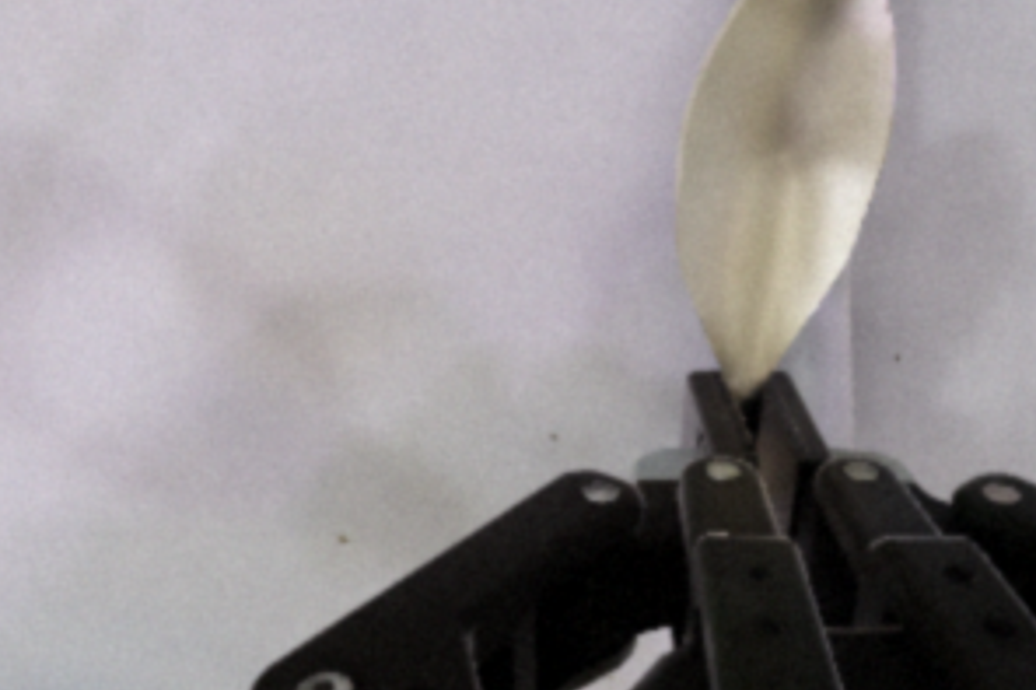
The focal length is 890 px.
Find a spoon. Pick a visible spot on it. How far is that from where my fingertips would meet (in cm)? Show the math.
Where the fingertips would meet: at (733, 416), depth ≈ 17.2 cm
Spoon: at (785, 176), depth ≈ 14.9 cm
Forward = object depth − fingertip depth = 14.9 − 17.2 = -2.3 cm
Right of the fingertips ≈ 0.5 cm
Down from the fingertips ≈ -3.9 cm
Total distance = √(forward² + right² + down²) = √((-2.3)² + 0.5² + (-3.9)²) = 4.6 cm
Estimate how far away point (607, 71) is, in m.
0.17
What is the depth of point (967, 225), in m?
0.22
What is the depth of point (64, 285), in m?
0.19
